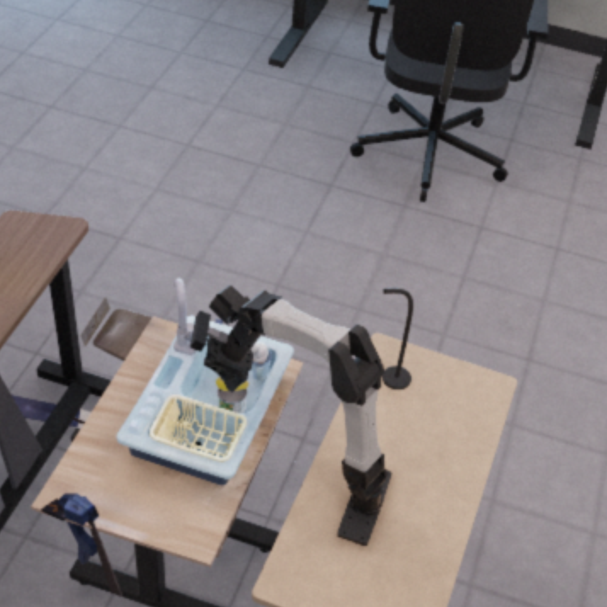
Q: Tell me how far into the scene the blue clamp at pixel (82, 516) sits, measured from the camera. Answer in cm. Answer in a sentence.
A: The distance between the lens and the blue clamp at pixel (82, 516) is 206 centimetres.
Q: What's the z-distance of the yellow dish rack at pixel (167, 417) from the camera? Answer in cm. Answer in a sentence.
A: The yellow dish rack at pixel (167, 417) lies at roughly 222 centimetres from the camera.
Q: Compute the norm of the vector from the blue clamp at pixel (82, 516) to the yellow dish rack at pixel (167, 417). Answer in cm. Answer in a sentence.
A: distance from the blue clamp at pixel (82, 516) to the yellow dish rack at pixel (167, 417) is roughly 28 centimetres
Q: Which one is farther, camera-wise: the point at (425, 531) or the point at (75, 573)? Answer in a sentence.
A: Between the point at (425, 531) and the point at (75, 573), the greater distance from the camera belongs to the point at (75, 573).
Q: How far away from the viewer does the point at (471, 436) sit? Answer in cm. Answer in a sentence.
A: Measured from the camera, the point at (471, 436) is 239 centimetres away.
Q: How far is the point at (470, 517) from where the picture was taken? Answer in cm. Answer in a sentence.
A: The camera sees the point at (470, 517) at a depth of 223 centimetres.
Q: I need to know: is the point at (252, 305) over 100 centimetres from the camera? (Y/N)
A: Y
